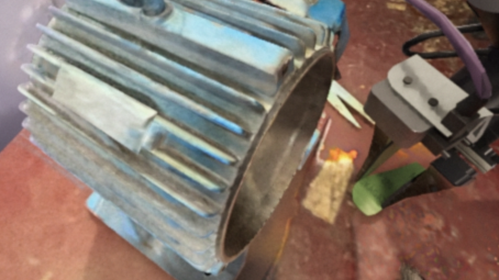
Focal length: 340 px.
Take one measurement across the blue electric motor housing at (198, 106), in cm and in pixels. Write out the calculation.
Actual span ≈ 25.5 cm
Edge pixels: (49, 19), (301, 167)
Span in the image = √((301 − 49)² + (167 − 19)²) = 292 px
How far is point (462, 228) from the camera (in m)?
0.33
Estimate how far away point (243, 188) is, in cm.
32.7
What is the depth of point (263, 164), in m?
0.34
